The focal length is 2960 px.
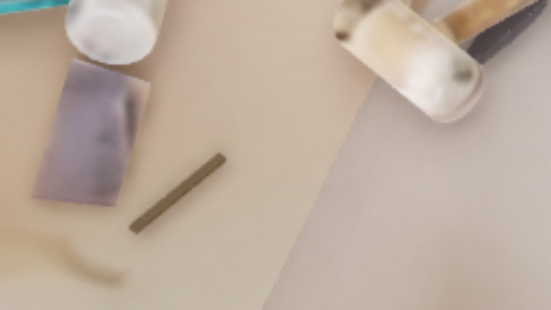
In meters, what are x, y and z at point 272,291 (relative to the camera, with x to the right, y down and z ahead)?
(-0.002, 0.069, 1.502)

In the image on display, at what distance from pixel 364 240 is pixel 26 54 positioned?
234 millimetres

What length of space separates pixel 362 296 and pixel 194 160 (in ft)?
0.429

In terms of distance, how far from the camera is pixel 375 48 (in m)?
1.560

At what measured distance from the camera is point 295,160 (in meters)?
1.555

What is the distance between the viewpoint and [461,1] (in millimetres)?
1620

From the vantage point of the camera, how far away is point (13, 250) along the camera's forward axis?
5.042 feet

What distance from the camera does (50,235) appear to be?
154.1 cm

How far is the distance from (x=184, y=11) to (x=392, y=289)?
23.2cm

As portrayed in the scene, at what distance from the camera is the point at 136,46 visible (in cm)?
159.2

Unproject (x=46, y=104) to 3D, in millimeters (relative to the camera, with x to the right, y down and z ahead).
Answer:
(-123, -27, 1602)

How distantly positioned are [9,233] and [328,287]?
173mm

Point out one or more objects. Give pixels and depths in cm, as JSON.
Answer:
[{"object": "teal handled mallet", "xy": [95, 3], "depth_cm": 157.8}, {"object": "wooden handled mallet", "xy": [397, 39], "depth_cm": 155.3}, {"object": "purple strip", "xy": [97, 117], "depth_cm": 158.6}]

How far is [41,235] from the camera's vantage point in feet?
5.057

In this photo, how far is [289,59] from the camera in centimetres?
160.3
